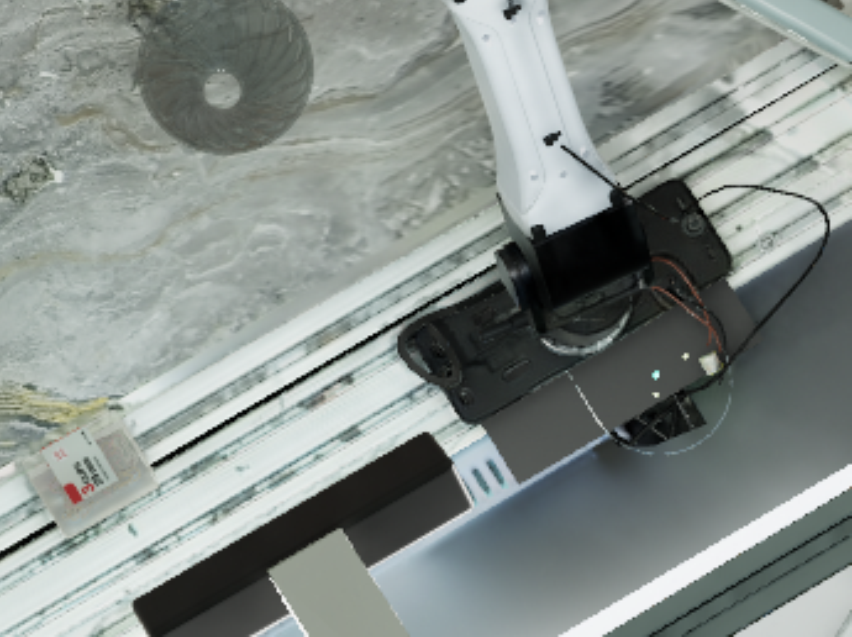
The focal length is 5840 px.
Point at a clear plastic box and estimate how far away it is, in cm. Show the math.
Pixel: (95, 457)
Edge pixels: (43, 501), (137, 446)
Size in the image = sqrt((137 - 43)^2 + (501 - 446)^2) = 109 px
Actual size ≈ 6.8 cm
Depth = focal length * actual size / size in the image = 5840 * 6.8 / 109 = 364.3 cm
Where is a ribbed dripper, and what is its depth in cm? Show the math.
Pixel: (225, 38)
Edge pixels: (135, 69), (313, 69)
Size in the image = 313 - 135 = 178 px
Actual size ≈ 11.0 cm
Depth = focal length * actual size / size in the image = 5840 * 11.0 / 178 = 360.9 cm
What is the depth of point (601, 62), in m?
3.714
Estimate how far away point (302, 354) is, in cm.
370.6
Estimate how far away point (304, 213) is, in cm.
369.8
